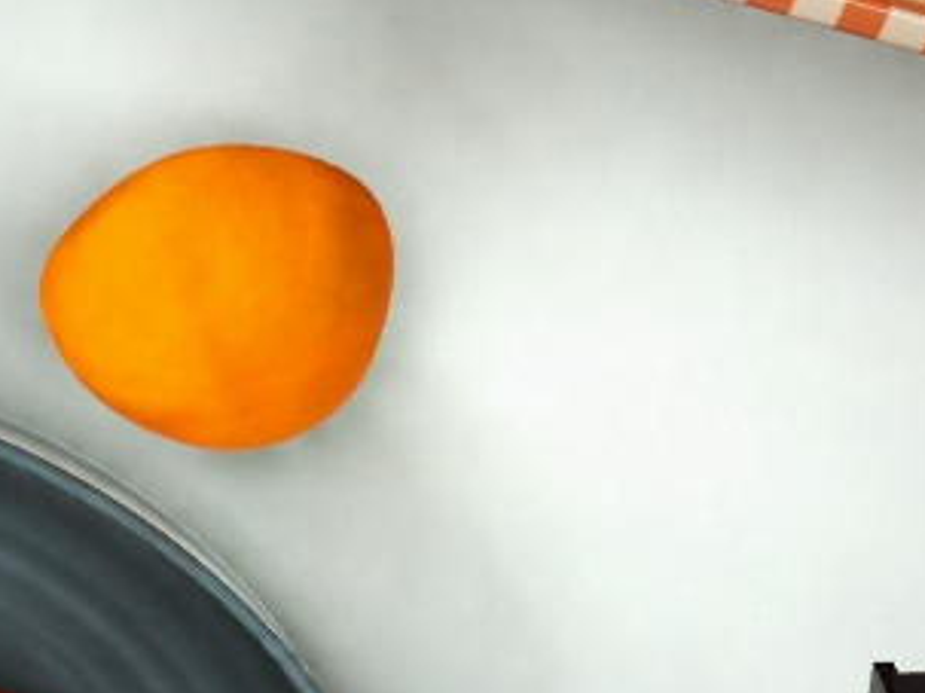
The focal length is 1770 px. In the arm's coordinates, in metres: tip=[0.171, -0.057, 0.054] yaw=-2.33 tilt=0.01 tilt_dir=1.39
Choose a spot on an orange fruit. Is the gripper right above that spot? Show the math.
Orange fruit: pixel (148, 319)
Going straight down, the gripper lands at: (419, 219)
Offset right in the image ≈ -0.041 m
Offset up in the image ≈ 0.000 m
Image right, in the arm's axes = (cos(yaw), sin(yaw)) = (cos(-2.33), sin(-2.33)) = (-0.688, -0.725)
Image up, in the arm's axes = (-sin(yaw), cos(yaw)) = (0.725, -0.688)
Move = offset right · image right + offset up · image up = -0.041 · (-0.688, -0.725) + 0.000 · (0.725, -0.688) = (0.028, 0.030) m
Target = tip + move = (0.171, -0.057) + (0.028, 0.030) = (0.199, -0.027) m
Distance to move = √(0.028² + 0.030²) = 0.041 m
Lined up (within 0.02 m)? 0.041 ≥ 0.02, so no
